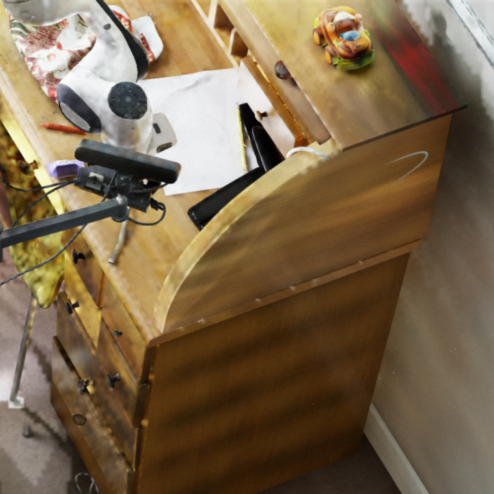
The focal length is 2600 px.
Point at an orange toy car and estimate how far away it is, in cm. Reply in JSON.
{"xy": [328, 26], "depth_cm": 449.1}
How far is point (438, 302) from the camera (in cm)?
496.9
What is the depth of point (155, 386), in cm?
483.0
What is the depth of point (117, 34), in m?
4.493
